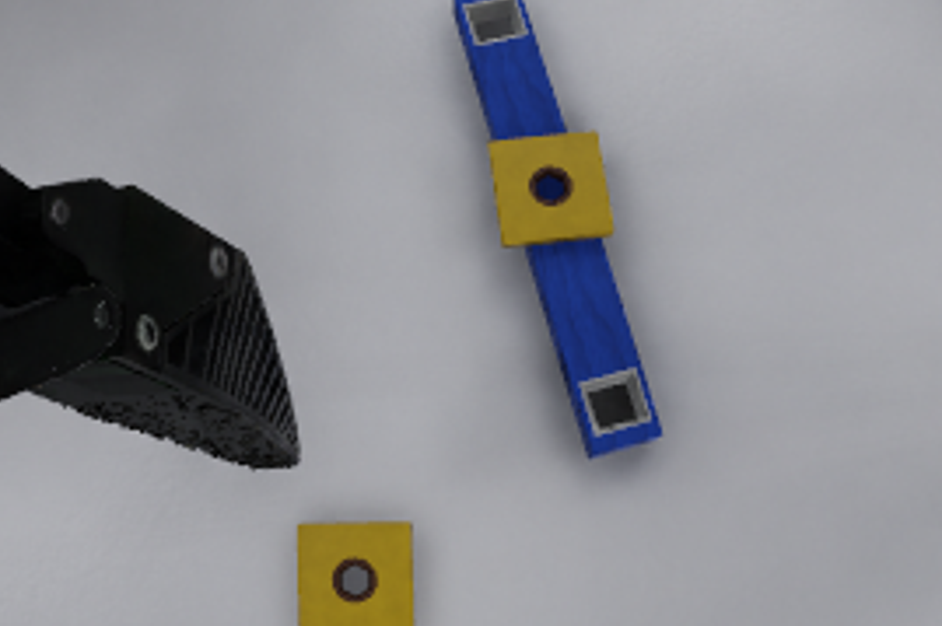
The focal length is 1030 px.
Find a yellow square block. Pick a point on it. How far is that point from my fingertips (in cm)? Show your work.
Where the fingertips would meet: at (288, 582), depth ≈ 20.1 cm
Yellow square block: at (330, 617), depth ≈ 23.9 cm
Forward = object depth − fingertip depth = 23.9 − 20.1 = 3.8 cm
Right of the fingertips ≈ -0.1 cm
Down from the fingertips ≈ 1.5 cm
Straight-line distance = √(forward² + right² + down²) = √(3.8² + (-0.1)² + 1.5²) = 4.1 cm
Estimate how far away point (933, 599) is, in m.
0.260
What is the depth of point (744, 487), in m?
0.259
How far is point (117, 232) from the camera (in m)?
0.124
